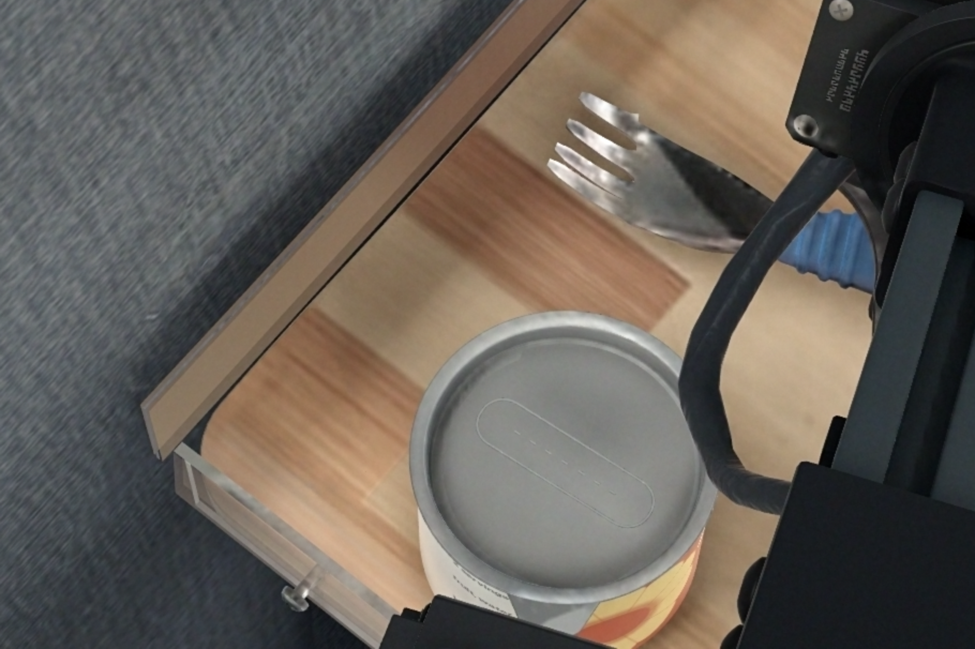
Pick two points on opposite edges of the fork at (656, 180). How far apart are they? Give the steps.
Physical size ≈ 2.4 cm
Opposite edges: (627, 226), (679, 145)
Size in the image = √((679 − 627)² + (226 − 145)²) = 96 px
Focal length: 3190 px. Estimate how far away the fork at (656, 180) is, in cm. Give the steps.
Depth = focal length × physical size ÷ size in the image = 3190 × 2.4 ÷ 96 = 79.8 cm
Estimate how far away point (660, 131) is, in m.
0.772
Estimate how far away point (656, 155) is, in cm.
74.1
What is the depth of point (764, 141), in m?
0.772
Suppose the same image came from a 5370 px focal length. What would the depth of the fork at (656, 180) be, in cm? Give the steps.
Depth = focal length × physical size ÷ size in the image = 5370 × 2.4 ÷ 96 = 134.2 cm
